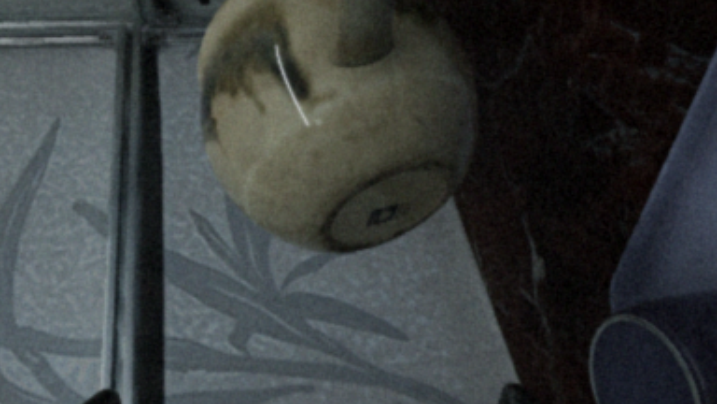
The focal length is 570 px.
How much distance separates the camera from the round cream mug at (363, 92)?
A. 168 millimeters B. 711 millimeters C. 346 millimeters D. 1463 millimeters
A.

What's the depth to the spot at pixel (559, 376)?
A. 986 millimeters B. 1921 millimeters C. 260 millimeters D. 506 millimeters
D.

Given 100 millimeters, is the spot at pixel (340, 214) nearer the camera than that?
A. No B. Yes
A.

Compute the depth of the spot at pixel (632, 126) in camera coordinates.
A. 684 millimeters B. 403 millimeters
B.

